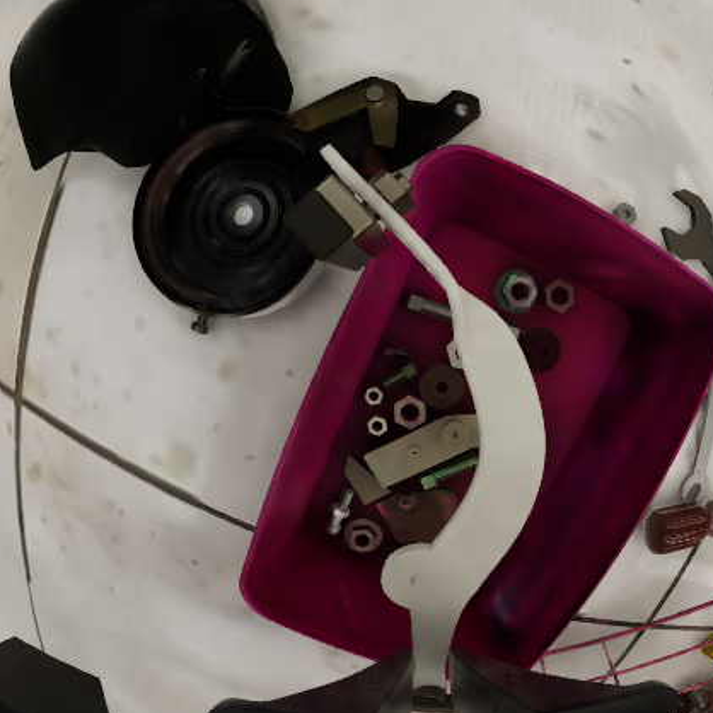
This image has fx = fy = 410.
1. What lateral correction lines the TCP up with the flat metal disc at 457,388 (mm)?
Right: 16 mm.
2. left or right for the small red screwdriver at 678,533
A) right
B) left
A
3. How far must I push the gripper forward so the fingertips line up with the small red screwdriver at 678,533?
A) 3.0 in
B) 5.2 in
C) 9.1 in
A
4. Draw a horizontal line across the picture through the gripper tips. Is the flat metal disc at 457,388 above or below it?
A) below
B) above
B
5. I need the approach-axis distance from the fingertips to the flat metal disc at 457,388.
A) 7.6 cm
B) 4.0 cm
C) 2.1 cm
A
